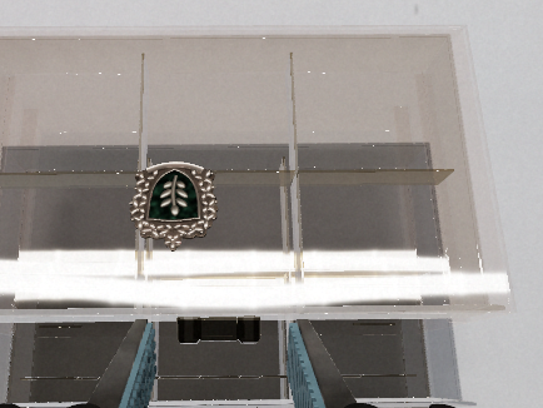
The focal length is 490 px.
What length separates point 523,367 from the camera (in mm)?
295

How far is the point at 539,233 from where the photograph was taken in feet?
1.07

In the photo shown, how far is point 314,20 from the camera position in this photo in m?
0.36

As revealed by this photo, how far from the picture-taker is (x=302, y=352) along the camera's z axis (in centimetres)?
16.4

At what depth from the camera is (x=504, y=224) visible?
0.32 metres

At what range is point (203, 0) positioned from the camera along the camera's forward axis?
35.8cm

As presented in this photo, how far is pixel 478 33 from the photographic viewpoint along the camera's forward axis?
37.1 cm

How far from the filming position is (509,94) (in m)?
0.36
